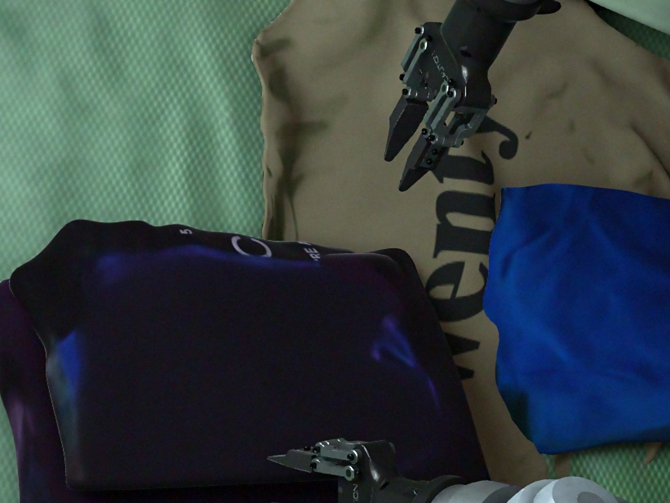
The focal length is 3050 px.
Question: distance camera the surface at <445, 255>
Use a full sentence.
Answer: The distance between the lens and the surface at <445, 255> is 252cm.

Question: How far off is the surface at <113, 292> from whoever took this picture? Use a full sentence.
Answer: The camera is separated from the surface at <113, 292> by 234cm.

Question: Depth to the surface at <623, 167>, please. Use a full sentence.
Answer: From the viewpoint of this photo, the surface at <623, 167> is 259cm away.

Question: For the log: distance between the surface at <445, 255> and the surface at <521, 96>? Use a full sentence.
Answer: A string stretched from the surface at <445, 255> to the surface at <521, 96> would measure 17cm.

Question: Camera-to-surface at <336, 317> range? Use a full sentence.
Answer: The photo places the surface at <336, 317> at a depth of 240cm.

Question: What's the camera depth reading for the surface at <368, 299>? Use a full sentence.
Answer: From where the picture was taken, the surface at <368, 299> is about 243cm away.

